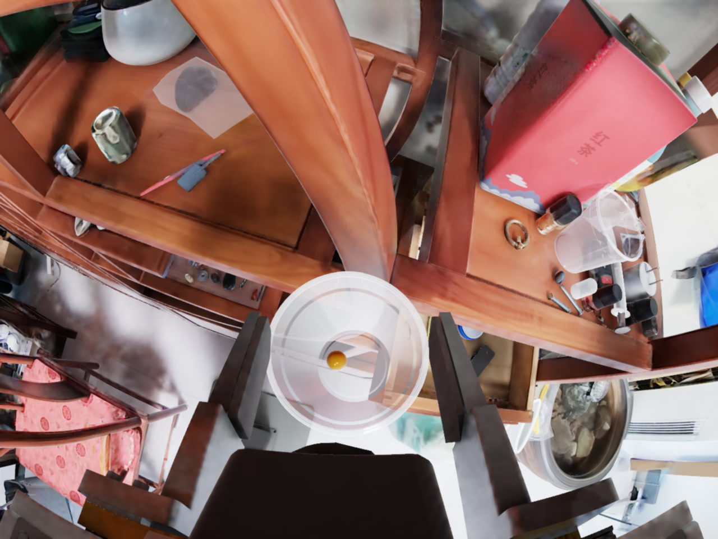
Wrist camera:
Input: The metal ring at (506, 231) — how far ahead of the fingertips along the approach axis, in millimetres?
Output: 137 mm
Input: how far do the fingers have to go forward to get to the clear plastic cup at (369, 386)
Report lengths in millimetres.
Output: 23 mm
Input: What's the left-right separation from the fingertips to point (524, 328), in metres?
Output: 0.125 m right
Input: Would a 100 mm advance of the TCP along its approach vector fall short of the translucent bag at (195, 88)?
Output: Yes
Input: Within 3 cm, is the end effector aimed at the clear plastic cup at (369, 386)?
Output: No
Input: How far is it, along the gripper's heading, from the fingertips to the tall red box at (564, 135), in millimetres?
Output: 111 mm
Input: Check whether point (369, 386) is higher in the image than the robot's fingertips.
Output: No
